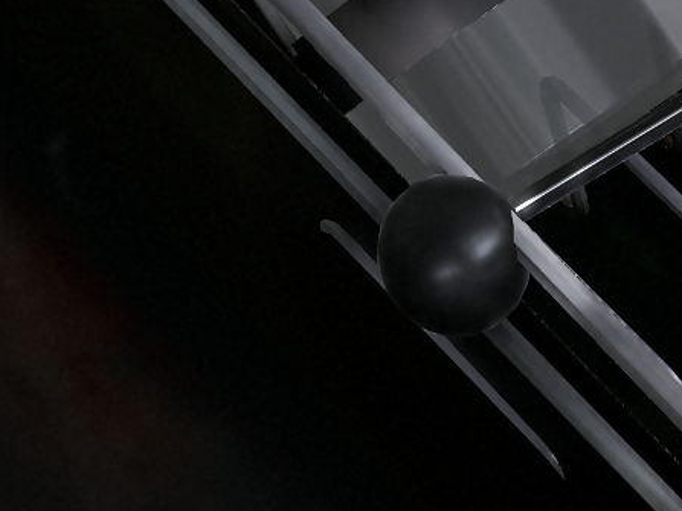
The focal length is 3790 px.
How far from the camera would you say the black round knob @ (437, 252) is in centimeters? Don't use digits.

fifty-four centimetres

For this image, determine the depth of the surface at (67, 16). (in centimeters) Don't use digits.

sixty-five centimetres

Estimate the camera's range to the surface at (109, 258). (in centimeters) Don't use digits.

seventy-four centimetres

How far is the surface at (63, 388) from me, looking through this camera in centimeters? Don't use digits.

seventy-three centimetres

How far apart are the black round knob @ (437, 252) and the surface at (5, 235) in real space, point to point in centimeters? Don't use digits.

twenty-two centimetres

